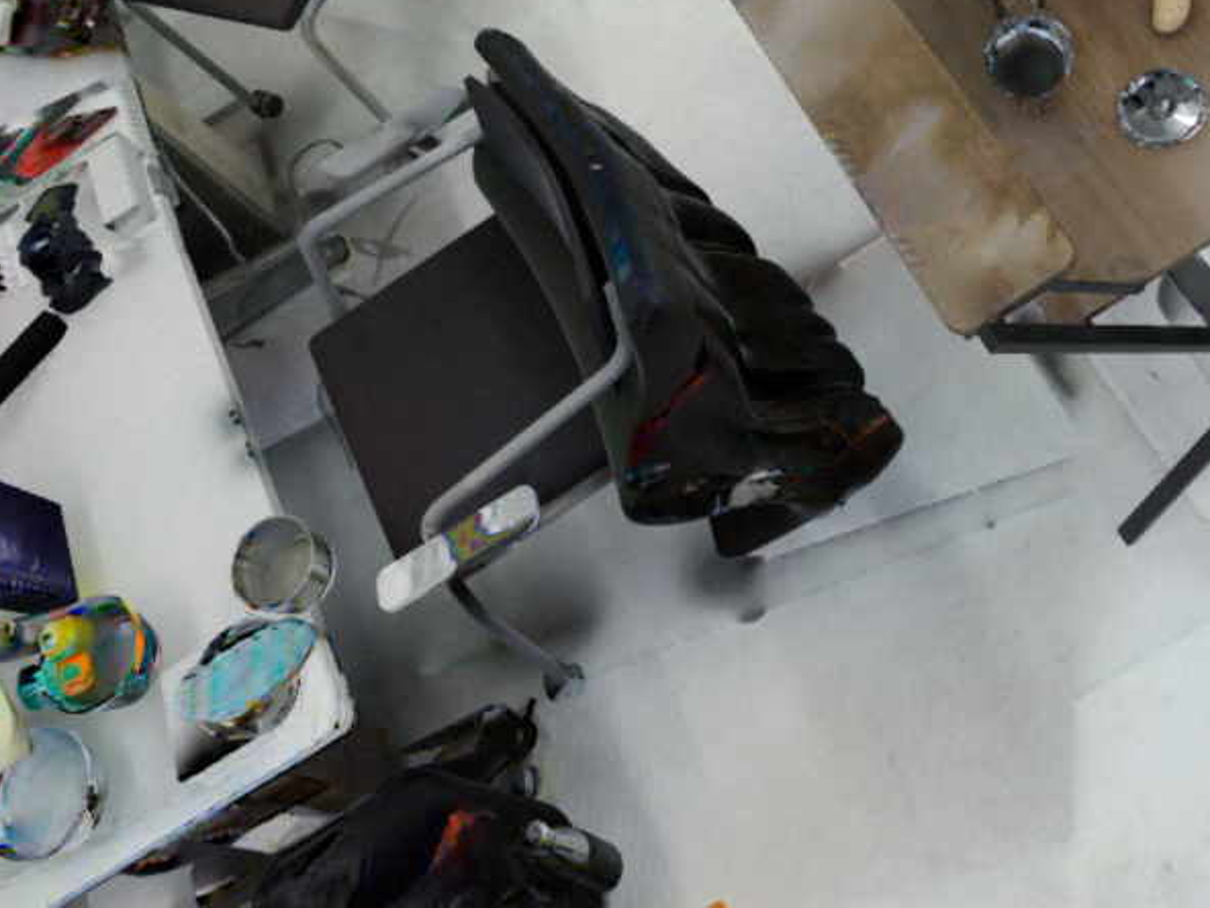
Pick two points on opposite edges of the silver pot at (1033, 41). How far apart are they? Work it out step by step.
Physical size ≈ 9.7 cm
Edge pixels: (989, 33), (1068, 73)
Size in pixels = √((1068 - 989)² + (73 - 33)²) = 89 px
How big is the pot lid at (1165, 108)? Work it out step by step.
Physical size ≈ 9.7 cm
Edge pixels: (1115, 108), (1207, 108)
Size in pixels = 1207 - 1115 = 92 px
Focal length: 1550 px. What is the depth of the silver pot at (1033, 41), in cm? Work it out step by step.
Depth = focal length · physical size / size in pixels = 1550 · 9.7 / 89 = 168.9 cm
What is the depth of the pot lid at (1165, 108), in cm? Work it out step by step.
Depth = focal length · physical size / size in pixels = 1550 · 9.7 / 92 = 163.4 cm
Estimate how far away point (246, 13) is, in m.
2.578
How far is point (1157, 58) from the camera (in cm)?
172.8
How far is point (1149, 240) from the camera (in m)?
1.645
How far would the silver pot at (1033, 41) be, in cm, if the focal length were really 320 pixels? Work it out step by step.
Depth = focal length · physical size / size in pixels = 320 · 9.7 / 89 = 34.9 cm
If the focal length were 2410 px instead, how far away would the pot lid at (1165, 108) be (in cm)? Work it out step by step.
Depth = focal length · physical size / size in pixels = 2410 · 9.7 / 92 = 254.1 cm
